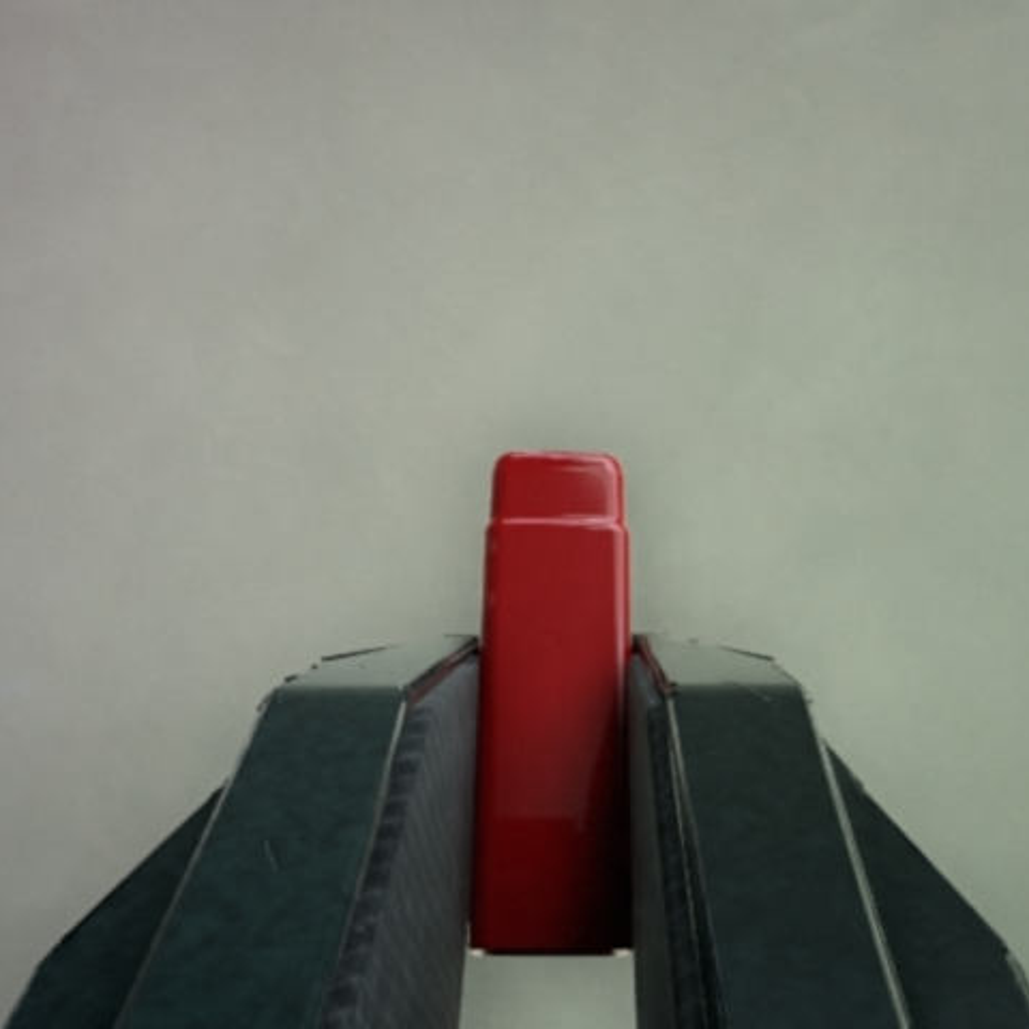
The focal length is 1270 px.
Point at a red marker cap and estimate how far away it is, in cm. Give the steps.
Position in the image: (532, 884)
Endpoints: (549, 452), (549, 955)
Size in pixels = 955 - 452 = 503 px
Physical size ≈ 3.5 cm
Depth = focal length × physical size / size in pixels = 1270 × 3.5 / 503 = 8.8 cm
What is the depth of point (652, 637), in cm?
9.3
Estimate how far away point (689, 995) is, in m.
0.047
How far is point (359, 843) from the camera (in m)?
0.054
